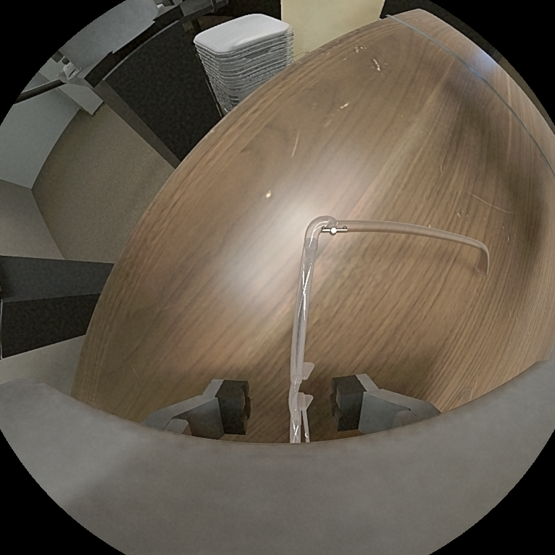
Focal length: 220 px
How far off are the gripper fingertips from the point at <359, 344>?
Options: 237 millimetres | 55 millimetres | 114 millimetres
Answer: 55 millimetres
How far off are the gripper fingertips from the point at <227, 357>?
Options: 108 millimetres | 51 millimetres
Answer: 51 millimetres
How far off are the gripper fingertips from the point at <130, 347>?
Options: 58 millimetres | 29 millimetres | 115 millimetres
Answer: 115 millimetres
